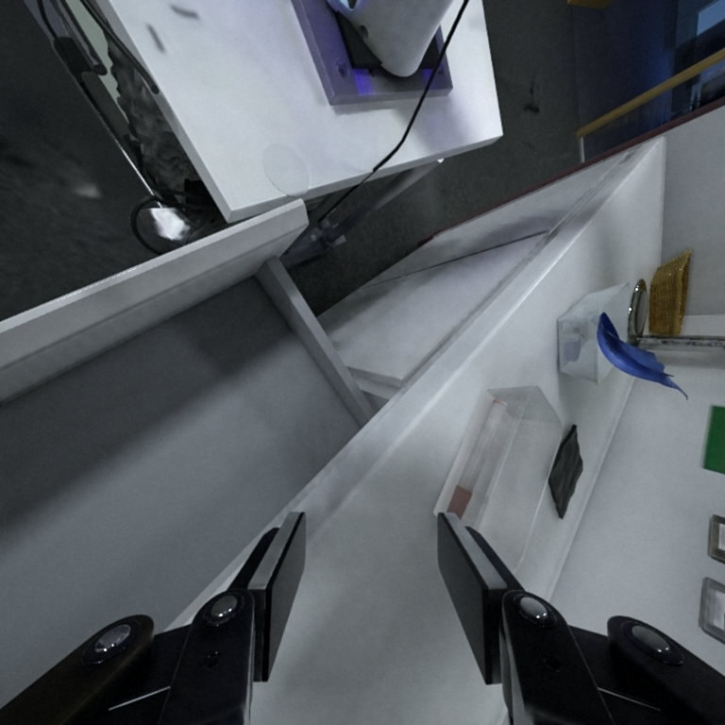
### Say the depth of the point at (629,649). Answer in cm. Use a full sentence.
From the look of it, the point at (629,649) is 4.3 cm from the camera.

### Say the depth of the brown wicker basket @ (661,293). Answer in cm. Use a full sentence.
From the look of it, the brown wicker basket @ (661,293) is 71.1 cm from the camera.

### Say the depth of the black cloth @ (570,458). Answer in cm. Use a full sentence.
From the look of it, the black cloth @ (570,458) is 42.9 cm from the camera.

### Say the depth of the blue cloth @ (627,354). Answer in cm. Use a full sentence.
From the look of it, the blue cloth @ (627,354) is 30.1 cm from the camera.

